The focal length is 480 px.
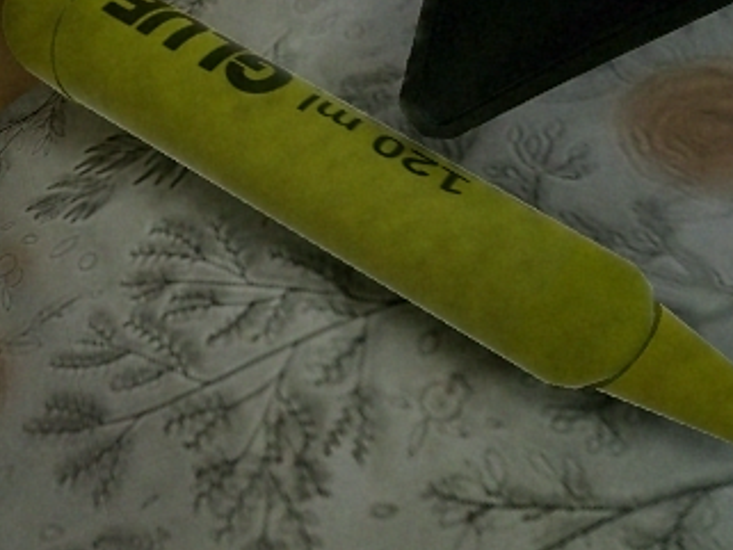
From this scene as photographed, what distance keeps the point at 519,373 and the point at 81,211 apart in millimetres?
137

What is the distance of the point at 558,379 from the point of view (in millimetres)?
108

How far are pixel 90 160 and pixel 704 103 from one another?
0.181 meters

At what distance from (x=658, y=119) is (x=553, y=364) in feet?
0.263

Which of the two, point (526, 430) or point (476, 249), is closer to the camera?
point (476, 249)

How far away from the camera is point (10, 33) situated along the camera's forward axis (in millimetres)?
117

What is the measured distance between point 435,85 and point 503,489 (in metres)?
0.089

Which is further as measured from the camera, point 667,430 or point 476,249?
point 667,430

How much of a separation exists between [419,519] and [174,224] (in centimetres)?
10.0

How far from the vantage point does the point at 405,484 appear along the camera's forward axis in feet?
0.401

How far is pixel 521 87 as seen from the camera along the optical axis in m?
0.088

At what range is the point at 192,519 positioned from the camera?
12.0 cm

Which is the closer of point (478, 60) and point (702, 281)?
point (478, 60)

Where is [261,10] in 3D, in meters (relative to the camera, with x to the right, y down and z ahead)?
(-0.039, -0.097, 0.160)

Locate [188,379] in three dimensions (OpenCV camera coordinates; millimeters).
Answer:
(-51, 29, 128)

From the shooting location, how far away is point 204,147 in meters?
0.111

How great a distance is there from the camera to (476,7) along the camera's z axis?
86mm

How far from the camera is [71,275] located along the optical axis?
0.445 feet

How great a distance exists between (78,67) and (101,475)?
0.373ft

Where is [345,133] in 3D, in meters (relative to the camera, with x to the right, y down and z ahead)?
(-0.006, -0.032, 0.106)

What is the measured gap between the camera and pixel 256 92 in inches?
4.22
